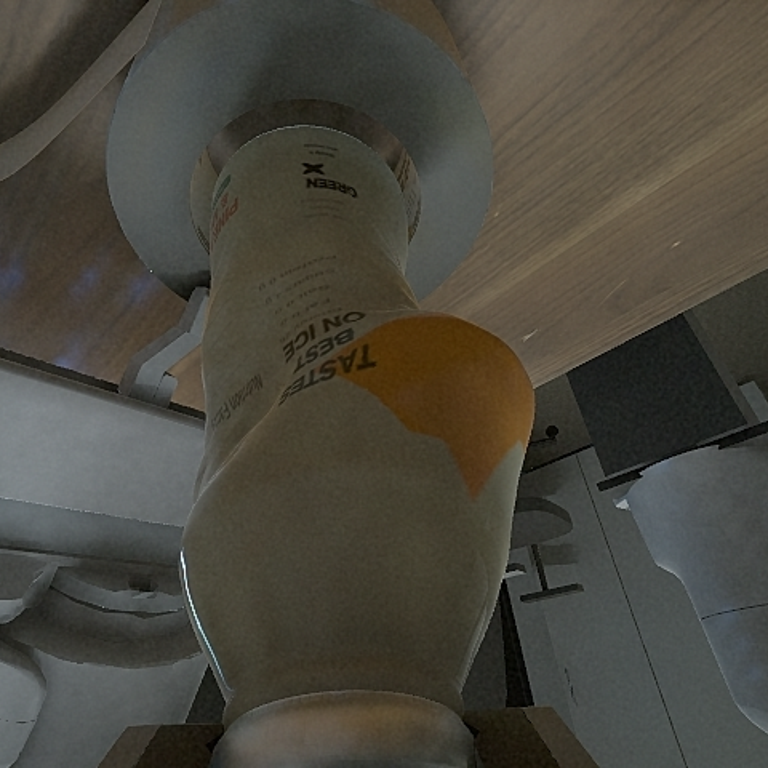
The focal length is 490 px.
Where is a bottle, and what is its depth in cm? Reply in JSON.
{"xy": [394, 448], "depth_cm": 7.8}
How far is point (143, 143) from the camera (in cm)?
14.6
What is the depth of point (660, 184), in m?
0.231
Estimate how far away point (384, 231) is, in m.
0.134
